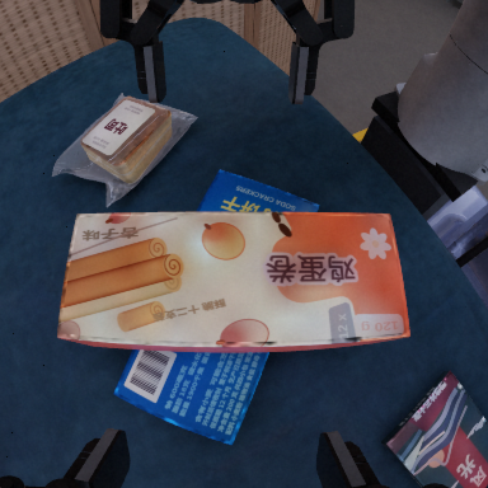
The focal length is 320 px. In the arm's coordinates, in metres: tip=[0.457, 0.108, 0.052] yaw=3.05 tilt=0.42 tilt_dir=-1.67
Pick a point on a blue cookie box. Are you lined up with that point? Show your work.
Blue cookie box: at (193, 395)
Going straight down, the gripper lands at: (226, 415)
Gap right in the picture ≈ -0.023 m
Gap up in the picture ≈ 0.014 m
Picture right, in the arm's axes = (cos(yaw), sin(yaw)) = (cos(3.05), sin(3.05)) = (-0.996, 0.091)
Picture up, in the arm's axes = (-sin(yaw), cos(yaw)) = (-0.091, -0.996)
Move = gap right * picture right + gap up * picture up = -0.023 * (-0.996, 0.091) + 0.014 * (-0.091, -0.996) = (0.022, -0.016) m
Goal = tip + move = (0.457, 0.108) + (0.022, -0.016) = (0.479, 0.092) m
Length of the move = sqrt(0.022^2 + (-0.016)^2) = 0.027 m
Lined up (within 0.02 m)? 0.027 >= 0.02, so no
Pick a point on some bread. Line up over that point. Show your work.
Bread: at (121, 160)
Going straight down, the gripper lands at: (226, 415)
Gap right in the picture ≈ -0.107 m
Gap up in the picture ≈ 0.228 m
Picture right, in the arm's axes = (cos(yaw), sin(yaw)) = (cos(3.05), sin(3.05)) = (-0.996, 0.091)
Picture up, in the arm's axes = (-sin(yaw), cos(yaw)) = (-0.091, -0.996)
Move = gap right * picture right + gap up * picture up = -0.107 * (-0.996, 0.091) + 0.228 * (-0.091, -0.996) = (0.086, -0.237) m
Goal = tip + move = (0.457, 0.108) + (0.086, -0.237) = (0.543, -0.129) m
Length of the move = sqrt(0.086^2 + (-0.237)^2) = 0.252 m
Lined up before moving (within 0.02 m)? 0.252 >= 0.02, so no
